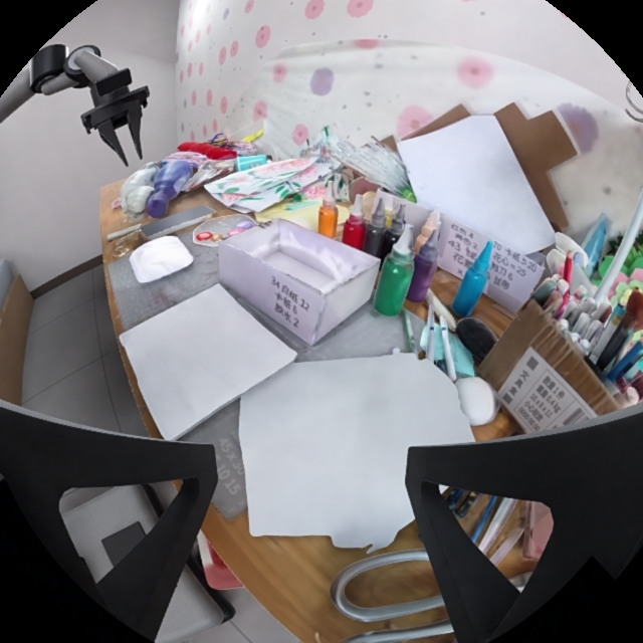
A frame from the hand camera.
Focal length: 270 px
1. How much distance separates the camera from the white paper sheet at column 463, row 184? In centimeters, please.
About 36.6 centimeters.
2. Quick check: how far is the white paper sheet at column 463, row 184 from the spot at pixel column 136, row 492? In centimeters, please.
They're about 103.1 centimeters apart.
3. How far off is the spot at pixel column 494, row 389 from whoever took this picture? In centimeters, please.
Around 23.5 centimeters.
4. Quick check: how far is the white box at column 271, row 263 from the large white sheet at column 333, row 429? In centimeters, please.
Just about 25.2 centimeters.
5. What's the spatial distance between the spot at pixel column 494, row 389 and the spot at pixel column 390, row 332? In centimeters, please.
About 13.4 centimeters.
